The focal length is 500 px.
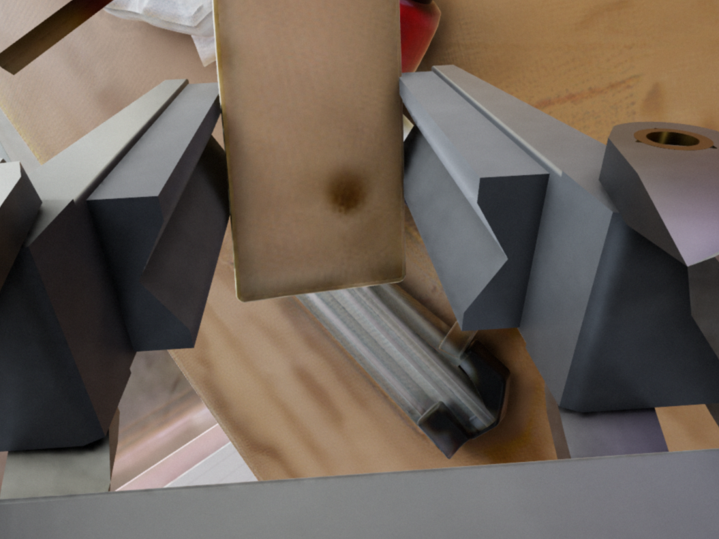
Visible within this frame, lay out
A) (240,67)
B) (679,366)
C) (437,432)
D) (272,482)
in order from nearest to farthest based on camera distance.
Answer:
(272,482) < (679,366) < (240,67) < (437,432)

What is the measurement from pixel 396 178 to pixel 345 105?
0.057 feet

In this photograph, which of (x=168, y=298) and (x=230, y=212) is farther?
(x=230, y=212)

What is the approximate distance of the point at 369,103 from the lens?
0.309 ft

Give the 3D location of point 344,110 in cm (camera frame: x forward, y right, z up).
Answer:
(9.2, -0.3, 3.0)

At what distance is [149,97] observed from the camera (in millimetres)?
84

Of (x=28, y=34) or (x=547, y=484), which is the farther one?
(x=28, y=34)

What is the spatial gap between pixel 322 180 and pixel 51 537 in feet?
0.255

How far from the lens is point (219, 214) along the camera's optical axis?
0.086 meters

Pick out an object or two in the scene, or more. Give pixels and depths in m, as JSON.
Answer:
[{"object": "tan wooden block", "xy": [300, 125], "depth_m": 0.090}]

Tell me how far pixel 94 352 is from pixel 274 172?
48mm

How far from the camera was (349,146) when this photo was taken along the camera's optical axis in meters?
0.094

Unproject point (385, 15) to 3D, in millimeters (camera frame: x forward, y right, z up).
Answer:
(94, 5, 49)

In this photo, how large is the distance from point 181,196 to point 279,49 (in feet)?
0.108

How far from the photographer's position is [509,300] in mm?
63

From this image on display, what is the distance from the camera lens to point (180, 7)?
0.315 meters

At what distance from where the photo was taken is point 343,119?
9.3 centimetres

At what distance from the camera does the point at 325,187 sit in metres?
0.093
